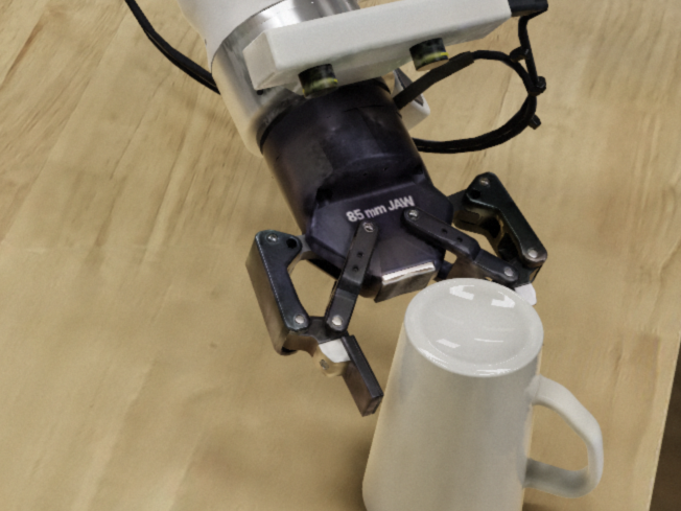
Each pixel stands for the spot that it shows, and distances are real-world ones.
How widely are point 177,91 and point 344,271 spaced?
32.8 centimetres

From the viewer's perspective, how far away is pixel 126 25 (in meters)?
1.436

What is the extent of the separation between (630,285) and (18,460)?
0.379 meters

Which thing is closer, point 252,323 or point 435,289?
point 435,289

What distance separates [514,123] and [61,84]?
1.073ft

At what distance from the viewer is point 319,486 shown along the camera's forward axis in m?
1.161

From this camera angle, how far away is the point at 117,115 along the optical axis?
4.489 feet

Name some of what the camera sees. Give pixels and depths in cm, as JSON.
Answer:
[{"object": "white mug", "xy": [419, 477], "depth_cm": 110.0}]

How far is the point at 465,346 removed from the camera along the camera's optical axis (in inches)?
41.99

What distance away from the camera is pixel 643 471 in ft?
3.904

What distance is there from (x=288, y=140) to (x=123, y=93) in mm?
277

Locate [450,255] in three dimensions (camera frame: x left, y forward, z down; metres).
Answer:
(-0.065, 1.303, 0.000)

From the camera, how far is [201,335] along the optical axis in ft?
4.049

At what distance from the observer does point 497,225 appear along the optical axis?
116.7 centimetres

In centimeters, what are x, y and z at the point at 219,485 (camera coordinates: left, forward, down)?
(6.3, 115.5, 12.0)

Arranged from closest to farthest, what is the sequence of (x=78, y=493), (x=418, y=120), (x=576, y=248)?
(x=78, y=493) → (x=418, y=120) → (x=576, y=248)

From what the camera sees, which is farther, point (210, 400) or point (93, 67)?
point (93, 67)

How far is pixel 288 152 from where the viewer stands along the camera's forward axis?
1.133m
